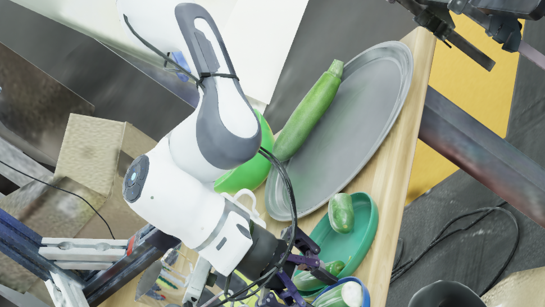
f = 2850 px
How far does the long green vegetable at (297, 125) lie from the point of view of this shot?
A: 15.1 feet
B: 8.1 feet
A
Is the point at (532, 257) or is the cut cucumber at (343, 213) the farther one from the camera?
A: the cut cucumber at (343, 213)
B: the point at (532, 257)
B
Compared to the point at (262, 247), how much farther from the lens is the point at (478, 289)?
A: 8.4 feet
B: 24.2 feet
C: 14.3 feet
D: 4.9 feet
D
Based on this photo, what's the distance between the cut cucumber at (343, 213) and the point at (262, 247)?
A: 2.3 feet
B: 1.3 feet
C: 0.4 feet
D: 0.8 feet
D
What's the length of the vector from the point at (532, 257) to the long green vegetable at (297, 125)?
A: 4.8 feet
B: 3.3 feet
B
